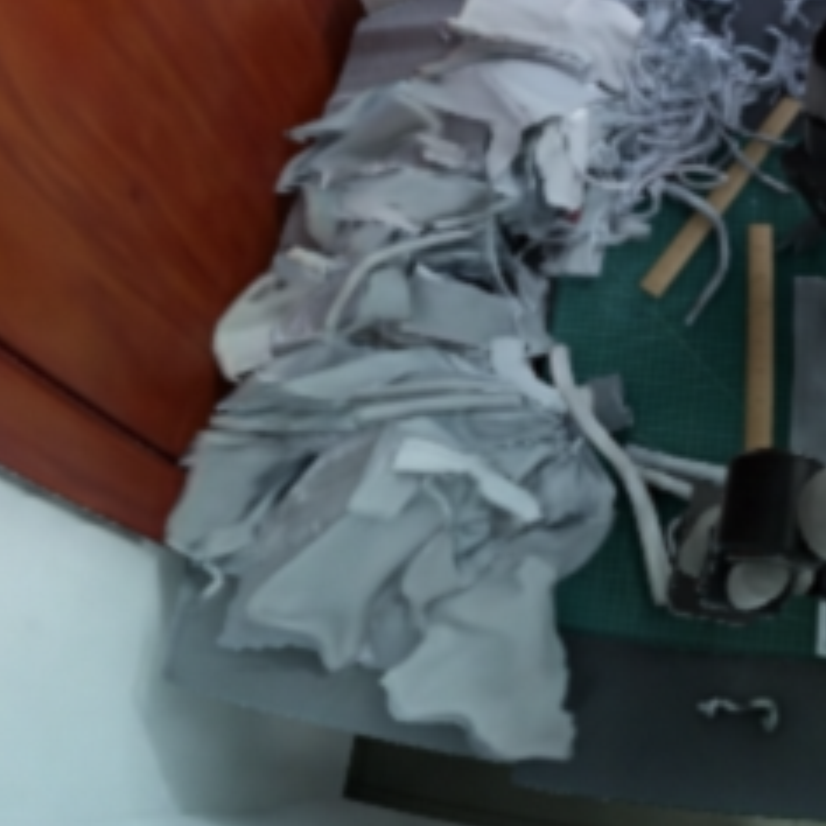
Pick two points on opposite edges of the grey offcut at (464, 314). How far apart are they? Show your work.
Physical span ≈ 11.8 cm
Endpoints: (410, 302), (517, 326)
Span in pixels = √((517 - 410)² + (326 - 302)²) = 110 px
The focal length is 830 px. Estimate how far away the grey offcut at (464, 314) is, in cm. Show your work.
Distance from the camera = focal length · physical span / span in pixels = 830 · 11.8 / 110 = 89.0 cm
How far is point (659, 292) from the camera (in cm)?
87.2
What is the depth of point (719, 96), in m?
0.948
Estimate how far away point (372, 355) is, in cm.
84.9
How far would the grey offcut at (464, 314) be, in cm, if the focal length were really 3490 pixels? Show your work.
Distance from the camera = focal length · physical span / span in pixels = 3490 · 11.8 / 110 = 374.4 cm
